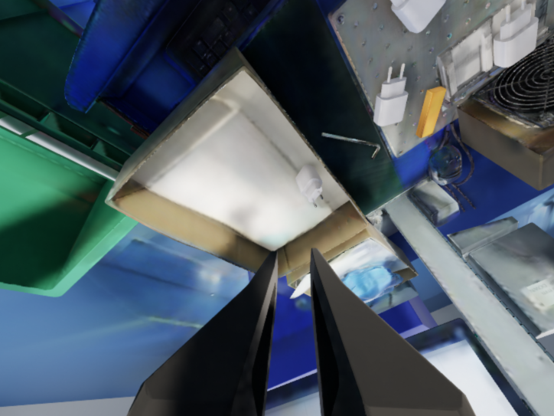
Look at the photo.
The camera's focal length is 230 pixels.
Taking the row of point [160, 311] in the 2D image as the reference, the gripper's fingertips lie above it.
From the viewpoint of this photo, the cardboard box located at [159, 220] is 34.2 cm away.
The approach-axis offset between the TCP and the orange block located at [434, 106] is 32.1 cm.
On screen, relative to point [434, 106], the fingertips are lower.
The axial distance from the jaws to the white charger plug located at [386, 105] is 28.0 cm.
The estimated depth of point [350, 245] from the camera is 48.5 cm.
